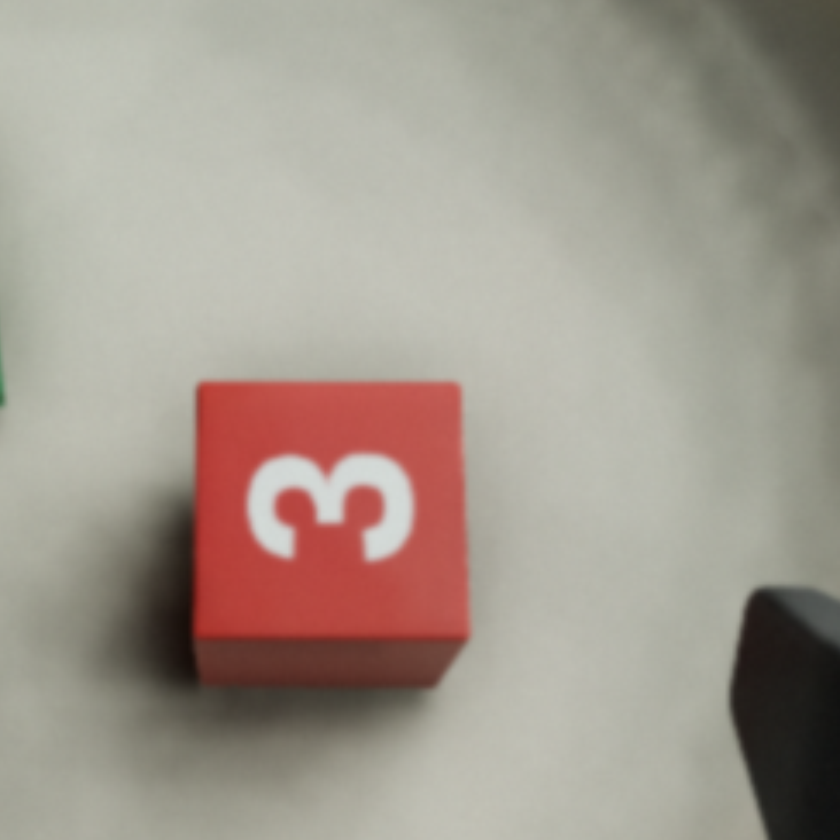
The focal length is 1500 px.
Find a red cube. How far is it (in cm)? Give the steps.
Pixel: (318, 494)
Opposite edges: (193, 535), (468, 535)
Apparent size = 468 - 193 = 275 px
Actual size ~ 3.0 cm
Depth = focal length * actual size / apparent size = 1500 * 3.0 / 275 = 16.4 cm
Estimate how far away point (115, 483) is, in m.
0.195
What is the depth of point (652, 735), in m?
0.187
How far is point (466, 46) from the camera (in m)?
0.212
